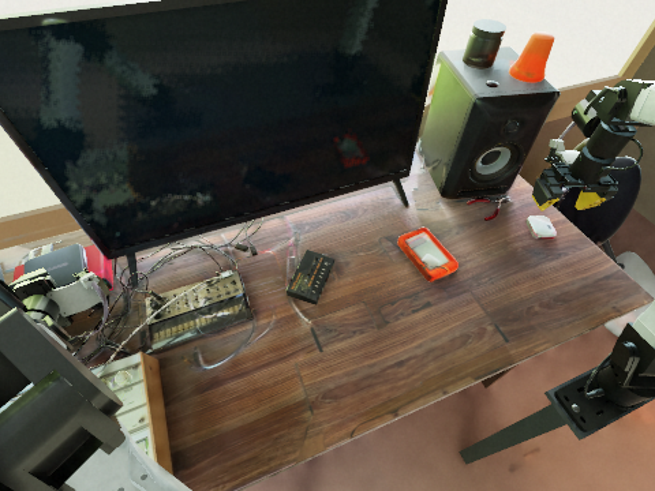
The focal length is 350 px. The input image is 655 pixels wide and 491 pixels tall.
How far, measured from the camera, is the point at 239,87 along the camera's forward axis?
0.586 meters

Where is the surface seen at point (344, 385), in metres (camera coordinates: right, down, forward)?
(0.030, 0.249, 0.627)

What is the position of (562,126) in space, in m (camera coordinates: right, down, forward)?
(1.060, -0.537, 1.585)

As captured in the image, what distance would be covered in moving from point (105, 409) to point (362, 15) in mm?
633

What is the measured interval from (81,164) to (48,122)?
7.7cm

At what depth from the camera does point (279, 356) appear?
0.658 meters

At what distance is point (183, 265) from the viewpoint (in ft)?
2.568

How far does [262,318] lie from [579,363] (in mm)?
1410

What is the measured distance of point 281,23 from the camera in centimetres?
54.1

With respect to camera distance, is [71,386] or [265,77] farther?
[265,77]

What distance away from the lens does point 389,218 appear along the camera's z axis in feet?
2.872

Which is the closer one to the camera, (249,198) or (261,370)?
(261,370)

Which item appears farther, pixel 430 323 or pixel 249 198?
pixel 249 198

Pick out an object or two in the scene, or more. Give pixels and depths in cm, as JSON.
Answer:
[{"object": "orange hard drive", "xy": [437, 258], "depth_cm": 77.7}, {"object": "orange cone", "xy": [536, 53], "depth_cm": 71.0}, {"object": "jar", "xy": [475, 57], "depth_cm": 76.0}, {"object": "small white case", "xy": [536, 229], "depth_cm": 83.7}, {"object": "speaker", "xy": [461, 111], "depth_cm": 76.0}, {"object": "small black synth", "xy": [318, 274], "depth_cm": 75.1}]

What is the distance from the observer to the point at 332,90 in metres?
0.654

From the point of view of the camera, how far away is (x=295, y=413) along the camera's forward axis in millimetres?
598

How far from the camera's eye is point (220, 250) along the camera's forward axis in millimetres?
800

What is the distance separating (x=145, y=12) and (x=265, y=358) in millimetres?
564
